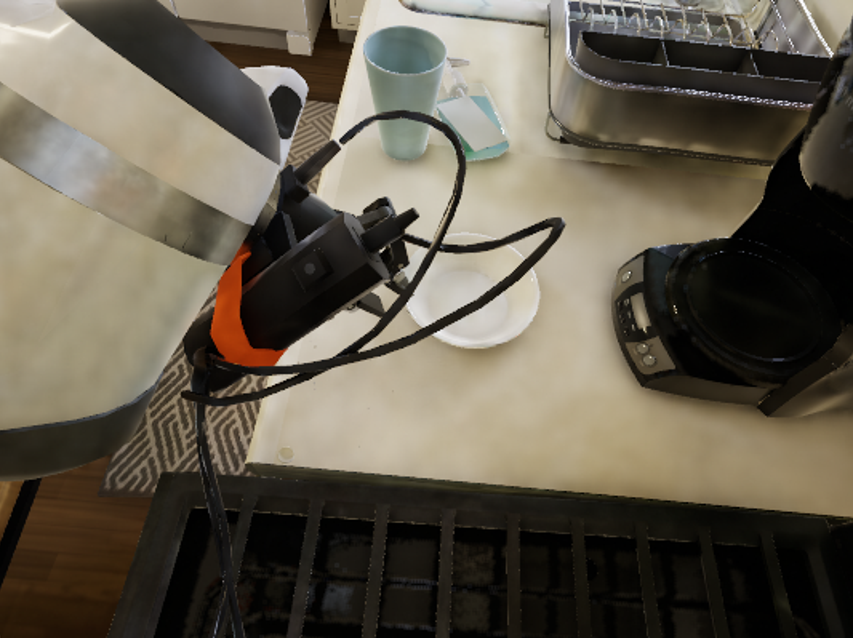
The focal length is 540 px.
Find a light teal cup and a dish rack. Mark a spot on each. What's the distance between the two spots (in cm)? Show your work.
Light teal cup: pixel (400, 85), depth ≈ 55.8 cm
Dish rack: pixel (588, 122), depth ≈ 60.6 cm
Difference in the image plane ≈ 20.7 cm
Depth difference = 60.6 - 55.8 = 4.8 cm
Straight-line distance = √(difference in the image plane² + depth difference²) = √(20.7² + 4.8²) = 21.2 cm
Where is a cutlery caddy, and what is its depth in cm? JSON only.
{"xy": [692, 59], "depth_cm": 58.6}
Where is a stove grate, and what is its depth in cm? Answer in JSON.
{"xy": [328, 494], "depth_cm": 41.8}
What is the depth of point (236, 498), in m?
0.41
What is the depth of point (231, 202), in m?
0.20
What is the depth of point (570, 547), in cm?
44.8
